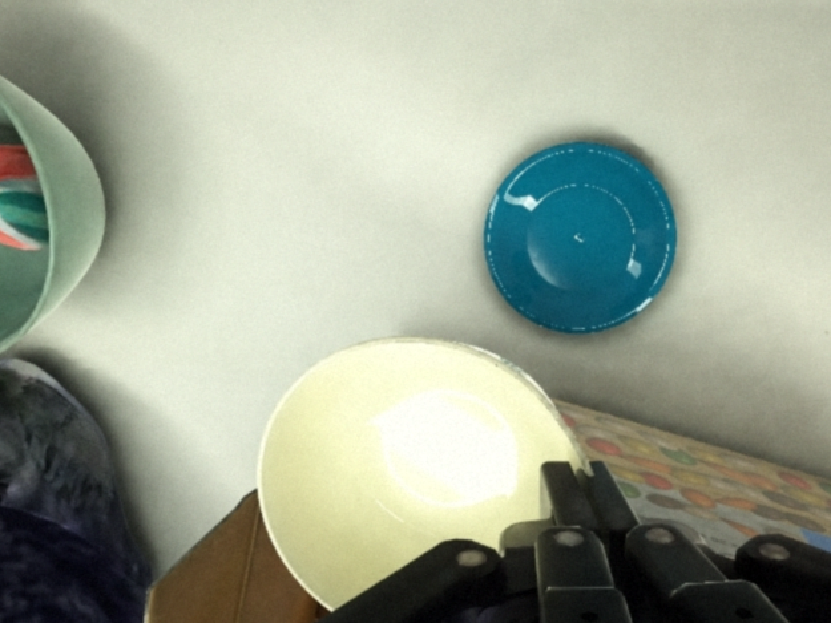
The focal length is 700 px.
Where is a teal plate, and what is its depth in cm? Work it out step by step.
Position in the image: (579, 243)
Endpoints: (484, 237), (676, 237)
Size in the image = 676 − 484 = 192 px
Physical size ≈ 9.9 cm
Distance from the camera = focal length × physical size ÷ size in the image = 700 × 9.9 ÷ 192 = 36.1 cm
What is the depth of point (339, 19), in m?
0.369
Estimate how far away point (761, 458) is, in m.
0.396
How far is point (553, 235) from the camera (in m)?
0.376
